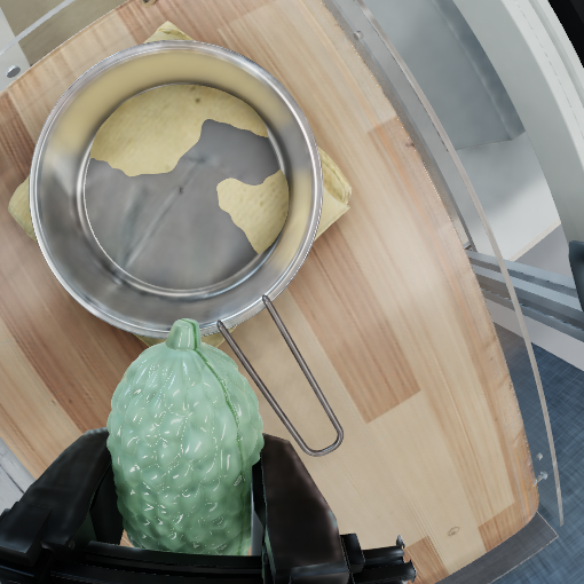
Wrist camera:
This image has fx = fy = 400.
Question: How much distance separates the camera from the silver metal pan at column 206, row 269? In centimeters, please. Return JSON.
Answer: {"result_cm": 15.2}

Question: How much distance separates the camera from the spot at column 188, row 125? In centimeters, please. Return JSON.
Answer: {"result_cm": 13.8}

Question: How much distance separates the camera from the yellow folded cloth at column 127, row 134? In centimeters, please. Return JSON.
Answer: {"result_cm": 13.5}

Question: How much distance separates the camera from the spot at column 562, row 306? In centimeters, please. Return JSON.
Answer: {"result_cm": 32.5}

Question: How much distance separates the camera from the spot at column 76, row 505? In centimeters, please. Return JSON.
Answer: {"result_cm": 6.8}

